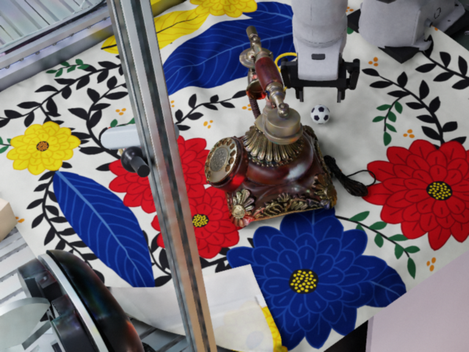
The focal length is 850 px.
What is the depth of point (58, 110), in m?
1.658
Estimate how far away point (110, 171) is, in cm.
154.1
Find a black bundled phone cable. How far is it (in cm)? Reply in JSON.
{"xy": [359, 192], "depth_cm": 145.3}
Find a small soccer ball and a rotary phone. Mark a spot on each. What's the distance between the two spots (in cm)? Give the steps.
Small soccer ball: at (316, 114), depth: about 156.2 cm
Rotary phone: at (247, 179), depth: about 141.1 cm
Difference across the image: about 17.8 cm
Depth difference = 156.2 - 141.1 = 15.1 cm
Distance = sqrt(difference across the image^2 + depth difference^2) = sqrt(17.8^2 + 15.1^2) = 23.3 cm
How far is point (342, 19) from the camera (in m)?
1.327
